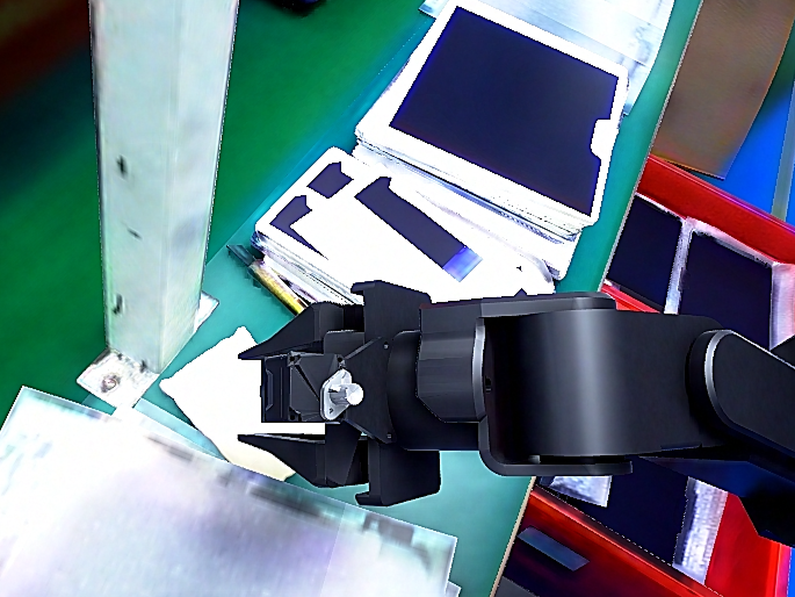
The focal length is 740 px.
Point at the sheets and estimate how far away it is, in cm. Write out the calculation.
Position in the image: (478, 98)
Edges: (405, 63), (607, 164)
Span in the image = √((607 − 405)² + (164 − 63)²) = 226 px
Real span ≈ 21.7 cm
Distance from the camera = focal length × real span / span in the image = 740 × 21.7 / 226 = 71.1 cm
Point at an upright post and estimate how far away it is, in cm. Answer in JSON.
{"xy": [176, 29], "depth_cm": 29.8}
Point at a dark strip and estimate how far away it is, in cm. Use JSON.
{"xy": [449, 245], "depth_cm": 60.7}
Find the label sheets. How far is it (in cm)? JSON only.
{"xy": [301, 201], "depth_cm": 60.2}
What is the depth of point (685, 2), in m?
1.07
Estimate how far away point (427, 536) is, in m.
0.45
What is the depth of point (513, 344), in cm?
31.4
